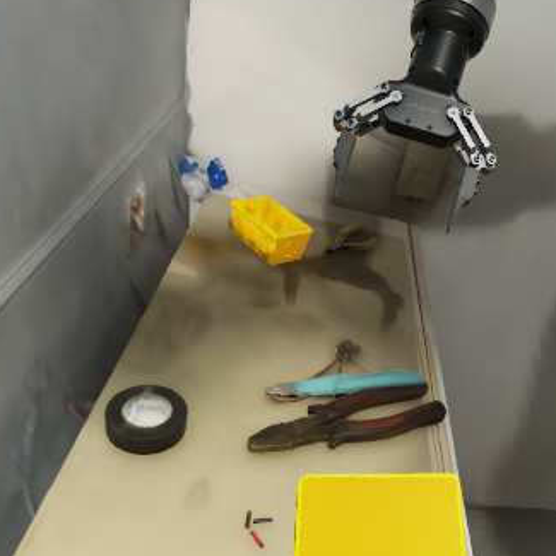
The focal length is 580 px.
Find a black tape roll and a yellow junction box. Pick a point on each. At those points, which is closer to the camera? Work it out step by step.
Black tape roll: pixel (141, 421), depth ≈ 51.1 cm
Yellow junction box: pixel (281, 238), depth ≈ 75.7 cm
Depths: 51.1 < 75.7
Answer: black tape roll
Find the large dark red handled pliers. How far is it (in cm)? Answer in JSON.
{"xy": [331, 423], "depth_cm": 56.0}
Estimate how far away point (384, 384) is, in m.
0.606
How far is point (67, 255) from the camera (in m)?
0.535
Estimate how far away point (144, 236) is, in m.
0.752
